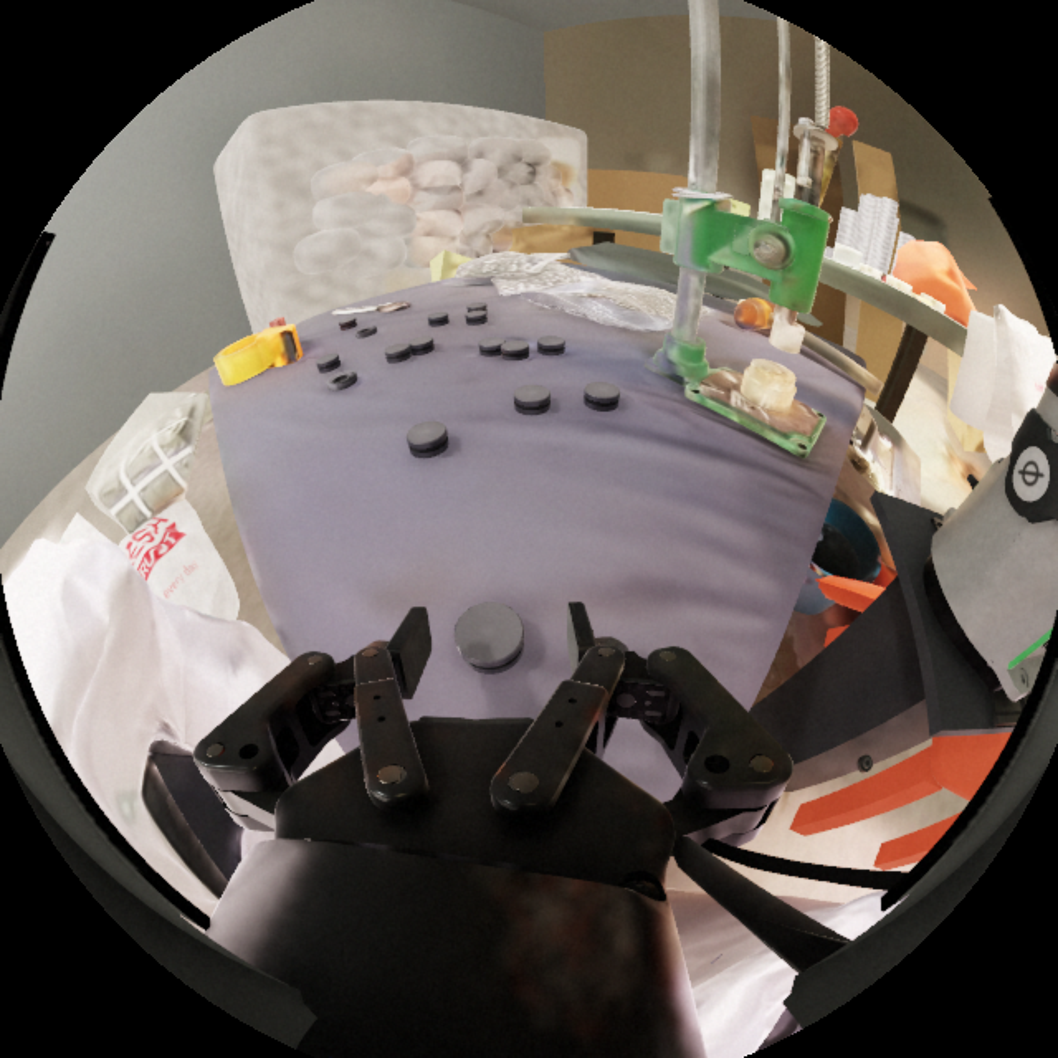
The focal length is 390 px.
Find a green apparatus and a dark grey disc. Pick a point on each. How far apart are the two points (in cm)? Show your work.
Green apparatus: pixel (791, 278), depth: about 23.9 cm
Dark grey disc: pixel (498, 648), depth: about 17.7 cm
Offset in the image plane: about 36.5 cm
Depth offset = 23.9 - 17.7 = 6.2 cm
Straight-line distance = sqrt(offset in the image plane^2 + depth offset^2) = sqrt(36.5^2 + 6.2^2) = 37.0 cm
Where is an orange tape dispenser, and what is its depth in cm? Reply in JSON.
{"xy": [262, 347], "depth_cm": 48.1}
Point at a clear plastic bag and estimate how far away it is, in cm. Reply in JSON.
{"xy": [481, 263], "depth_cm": 76.0}
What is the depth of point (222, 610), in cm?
57.3
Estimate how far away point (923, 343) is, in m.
0.700
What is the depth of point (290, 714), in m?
0.089
